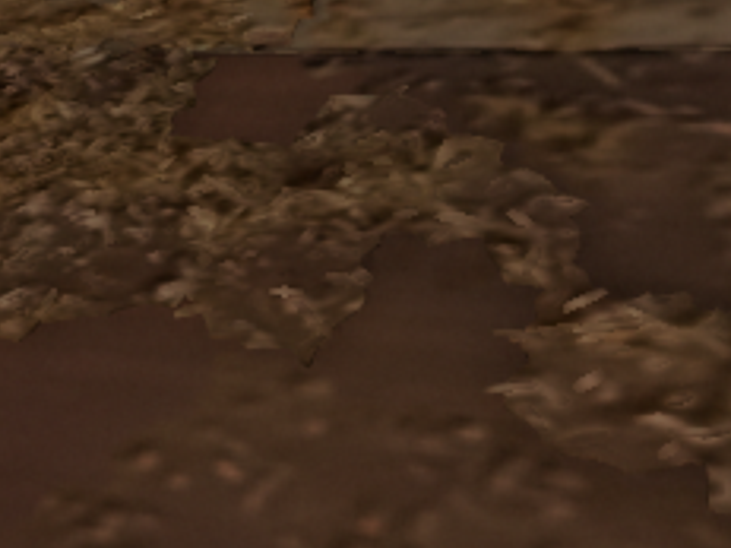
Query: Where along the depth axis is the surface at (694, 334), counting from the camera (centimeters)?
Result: That's 14.3 centimetres.
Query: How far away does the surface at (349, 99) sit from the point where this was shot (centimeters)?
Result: Roughly 18.9 centimetres from the viewpoint.
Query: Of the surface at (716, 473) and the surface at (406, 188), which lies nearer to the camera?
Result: I'd say the surface at (716, 473).
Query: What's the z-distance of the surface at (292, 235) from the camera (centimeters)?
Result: 16.5 centimetres from the camera.
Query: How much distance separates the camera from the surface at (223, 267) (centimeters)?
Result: I'd say 15.9 centimetres.
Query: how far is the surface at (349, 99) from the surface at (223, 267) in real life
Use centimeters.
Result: Roughly 4.9 centimetres in a straight line.
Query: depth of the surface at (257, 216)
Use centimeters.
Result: It's about 16.9 centimetres away.
